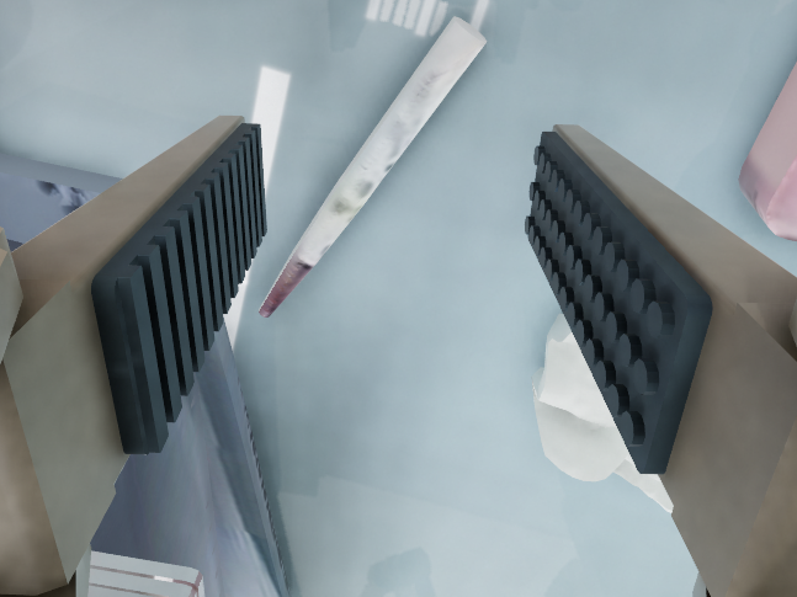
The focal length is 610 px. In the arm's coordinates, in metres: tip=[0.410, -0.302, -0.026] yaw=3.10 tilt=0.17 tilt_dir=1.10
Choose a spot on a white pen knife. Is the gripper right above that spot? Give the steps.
White pen knife: pixel (377, 148)
Where the gripper would land: (410, 91)
Gap right in the image ≈ -0.007 m
Gap up in the image ≈ -0.013 m
Image right, in the arm's axes = (cos(yaw), sin(yaw)) = (cos(3.10), sin(3.10)) = (-0.999, 0.042)
Image up, in the arm's axes = (-sin(yaw), cos(yaw)) = (-0.042, -0.999)
Move = gap right × image right + gap up × image up = -0.007 × (-0.999, 0.042) + (-0.013) × (-0.042, -0.999) = (0.008, 0.013) m
New position = tip + move = (0.410, -0.302) + (0.008, 0.013) = (0.418, -0.289) m
Length of the move = √(0.008² + 0.013²) = 0.015 m
Lined up (within 0.02 m)? 0.015 < 0.02, so yes
